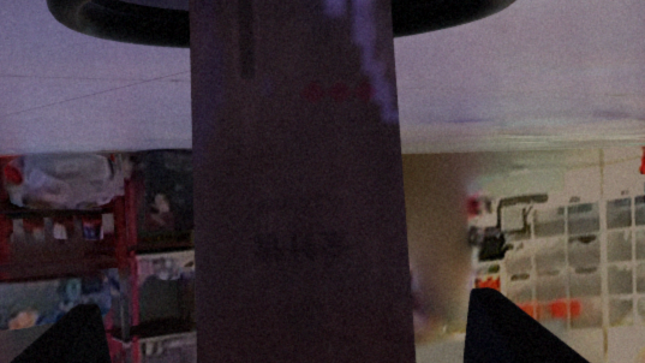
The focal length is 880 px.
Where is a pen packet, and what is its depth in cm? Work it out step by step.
Location: (274, 285)
Edges: (193, 187), (403, 182)
Size in the image = sqrt((403 - 193)^2 + (187 - 182)^2) = 210 px
True size ≈ 3.2 cm
Distance = focal length * true size / size in the image = 880 * 3.2 / 210 = 13.4 cm
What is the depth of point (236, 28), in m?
0.137
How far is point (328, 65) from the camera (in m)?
0.136
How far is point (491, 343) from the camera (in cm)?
9.9
